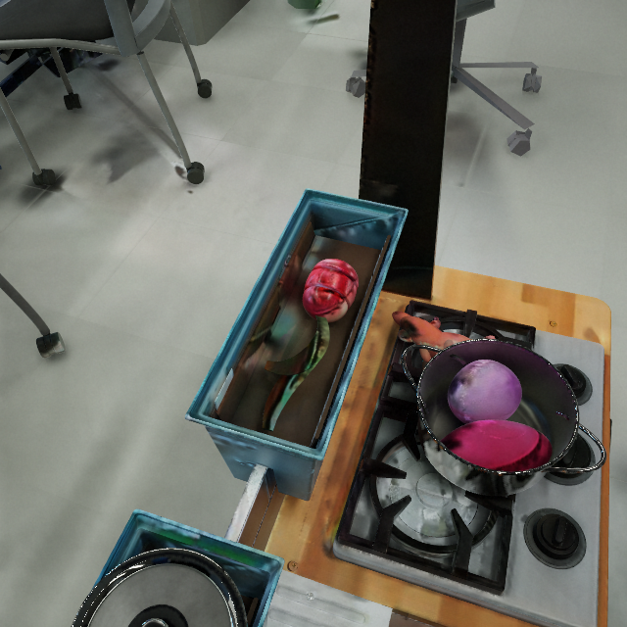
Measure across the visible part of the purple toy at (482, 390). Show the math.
Physical size: about 6.3 cm
Edges: (447, 394), (521, 387)
Size in pixels = sqrt((521 - 447)^2 + (394 - 387)^2) = 74 px
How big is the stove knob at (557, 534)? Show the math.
Physical size: about 3.6 cm
Edges: (541, 551), (571, 521)
Size in pixels = sqrt((571 - 541)^2 + (551 - 521)^2) = 42 px
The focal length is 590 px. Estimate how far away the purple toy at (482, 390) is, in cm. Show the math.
Distance = focal length * physical size / size in pixels = 590 * 6.3 / 74 = 50.2 cm
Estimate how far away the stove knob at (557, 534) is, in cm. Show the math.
Distance = focal length * physical size / size in pixels = 590 * 3.6 / 42 = 50.6 cm
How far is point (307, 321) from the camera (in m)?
0.51
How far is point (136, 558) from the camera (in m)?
0.35
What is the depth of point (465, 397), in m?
0.51
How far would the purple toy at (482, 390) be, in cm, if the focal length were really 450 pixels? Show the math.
Distance = focal length * physical size / size in pixels = 450 * 6.3 / 74 = 38.3 cm
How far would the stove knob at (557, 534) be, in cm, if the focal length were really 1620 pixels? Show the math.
Distance = focal length * physical size / size in pixels = 1620 * 3.6 / 42 = 138.9 cm
